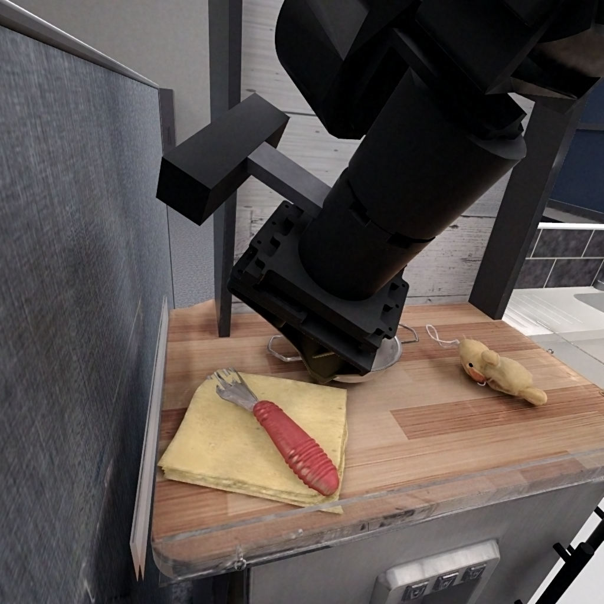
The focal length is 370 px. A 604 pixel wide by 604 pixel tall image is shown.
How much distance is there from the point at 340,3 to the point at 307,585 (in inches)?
14.15

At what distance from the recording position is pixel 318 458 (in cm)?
22.8

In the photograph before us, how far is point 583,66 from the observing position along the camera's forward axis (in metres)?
0.124

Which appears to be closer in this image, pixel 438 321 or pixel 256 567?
pixel 256 567

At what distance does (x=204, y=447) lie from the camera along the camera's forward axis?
244 millimetres

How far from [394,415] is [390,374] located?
0.053 meters

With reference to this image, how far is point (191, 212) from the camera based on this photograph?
178 millimetres

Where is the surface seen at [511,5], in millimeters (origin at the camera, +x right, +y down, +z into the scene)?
(52, -74, 91)

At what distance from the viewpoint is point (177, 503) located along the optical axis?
213 mm

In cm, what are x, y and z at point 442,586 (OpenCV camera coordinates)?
(11.9, 24.0, 31.1)

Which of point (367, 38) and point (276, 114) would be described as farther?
point (276, 114)

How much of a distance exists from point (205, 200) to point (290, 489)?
170 millimetres

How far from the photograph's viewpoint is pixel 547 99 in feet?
0.446

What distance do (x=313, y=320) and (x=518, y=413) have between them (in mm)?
214

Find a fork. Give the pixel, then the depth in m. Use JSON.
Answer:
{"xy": [318, 468], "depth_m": 0.223}

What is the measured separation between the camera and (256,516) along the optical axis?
0.211 m

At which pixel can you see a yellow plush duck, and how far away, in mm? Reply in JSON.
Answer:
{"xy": [479, 363], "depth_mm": 332}

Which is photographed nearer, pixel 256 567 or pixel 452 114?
pixel 452 114

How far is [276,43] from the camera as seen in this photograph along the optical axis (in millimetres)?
180
